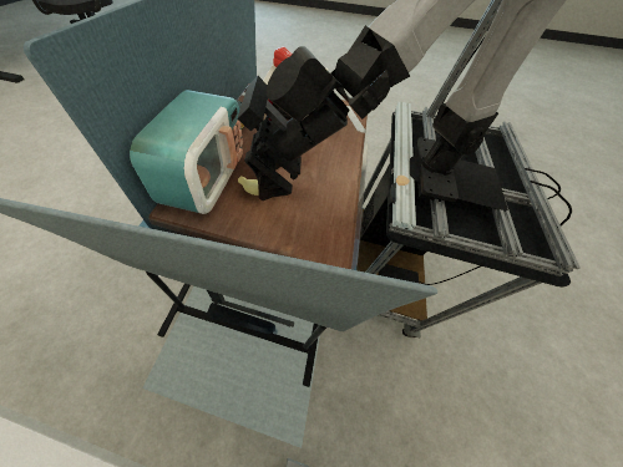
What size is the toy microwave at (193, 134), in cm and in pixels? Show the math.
True span ≈ 23.0 cm
Endpoints: (157, 202), (216, 94)
Apparent span = √((216 - 157)² + (202 - 94)²) = 123 px
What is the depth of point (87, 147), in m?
1.564
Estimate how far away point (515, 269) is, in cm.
46.7
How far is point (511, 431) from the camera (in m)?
0.810
